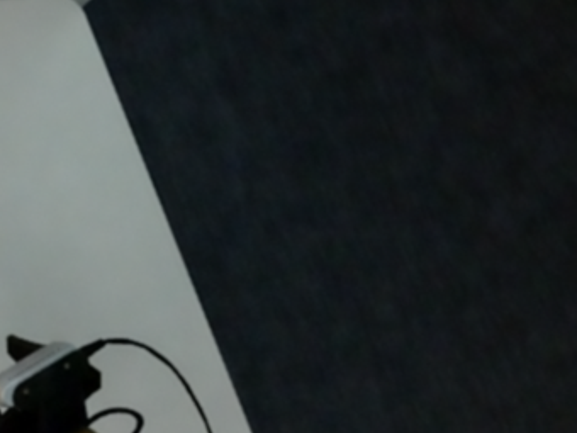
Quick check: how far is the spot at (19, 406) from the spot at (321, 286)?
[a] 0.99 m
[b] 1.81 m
[b]
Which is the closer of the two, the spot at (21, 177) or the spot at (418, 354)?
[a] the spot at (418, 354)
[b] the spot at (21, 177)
[b]
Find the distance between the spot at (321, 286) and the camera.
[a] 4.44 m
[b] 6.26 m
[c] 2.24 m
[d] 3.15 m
[d]
